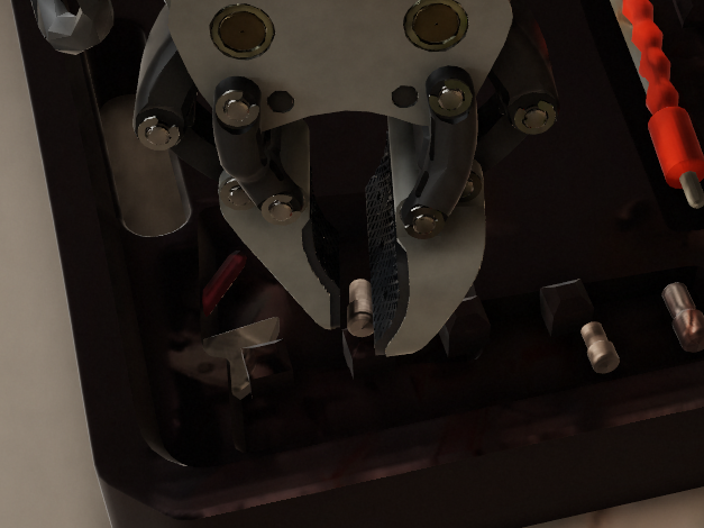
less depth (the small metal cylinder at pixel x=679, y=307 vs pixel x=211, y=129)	Pixel x=211, y=129
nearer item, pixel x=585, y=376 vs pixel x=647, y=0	Pixel x=585, y=376
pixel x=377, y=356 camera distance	431 millimetres
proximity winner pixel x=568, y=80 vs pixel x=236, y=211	Pixel x=236, y=211
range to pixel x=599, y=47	521 millimetres
